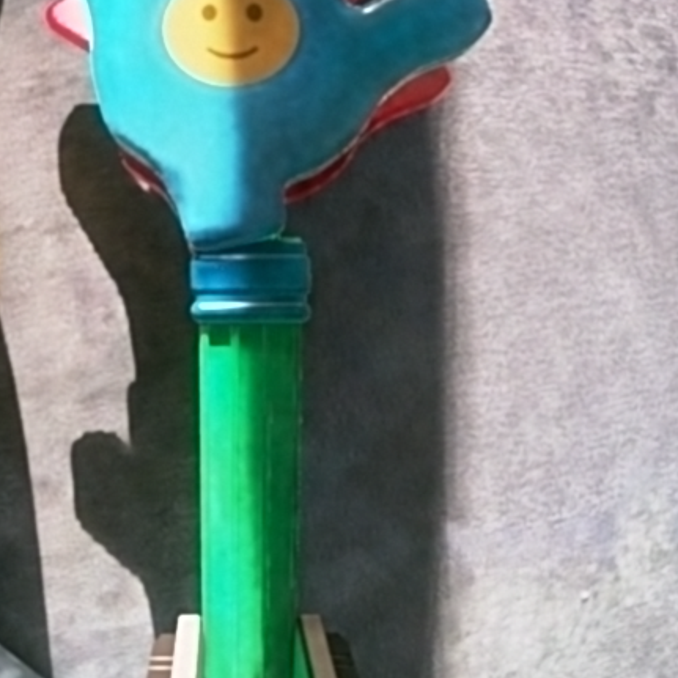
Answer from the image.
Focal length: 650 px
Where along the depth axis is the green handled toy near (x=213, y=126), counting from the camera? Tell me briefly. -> Approximately 14.6 cm.
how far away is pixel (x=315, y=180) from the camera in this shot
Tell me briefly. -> 17.4 cm, roughly.
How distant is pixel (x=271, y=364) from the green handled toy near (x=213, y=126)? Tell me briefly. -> About 5.9 cm.
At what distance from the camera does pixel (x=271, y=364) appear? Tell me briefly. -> 15.6 cm.
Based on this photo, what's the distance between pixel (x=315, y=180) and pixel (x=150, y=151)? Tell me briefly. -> About 4.7 cm.
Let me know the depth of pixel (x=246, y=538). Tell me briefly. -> That's 15.8 cm.
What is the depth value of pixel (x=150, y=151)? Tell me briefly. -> Approximately 14.5 cm.
